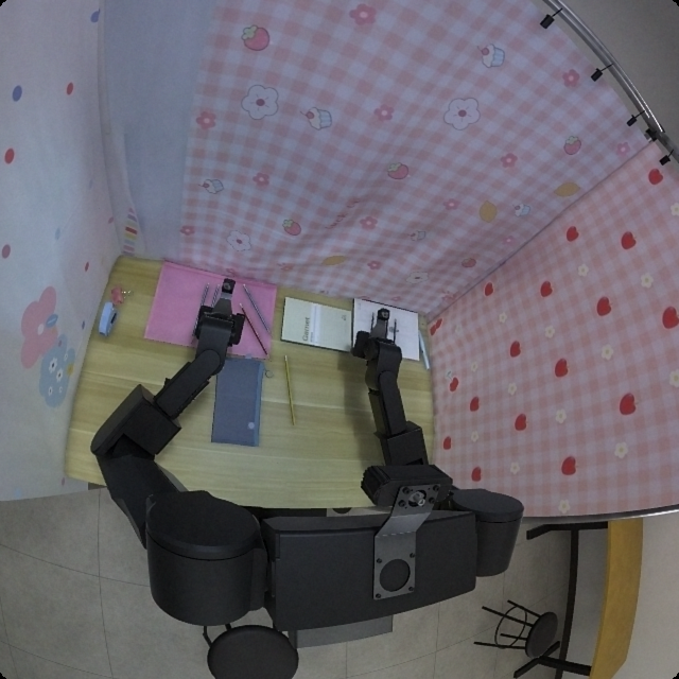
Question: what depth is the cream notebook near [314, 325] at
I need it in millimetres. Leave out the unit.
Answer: 944

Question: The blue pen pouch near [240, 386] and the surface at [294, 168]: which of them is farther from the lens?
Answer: blue pen pouch near [240, 386]

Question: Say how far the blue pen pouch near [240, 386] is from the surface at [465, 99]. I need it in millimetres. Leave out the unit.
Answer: 795

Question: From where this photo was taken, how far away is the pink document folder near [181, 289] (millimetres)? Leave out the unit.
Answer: 831

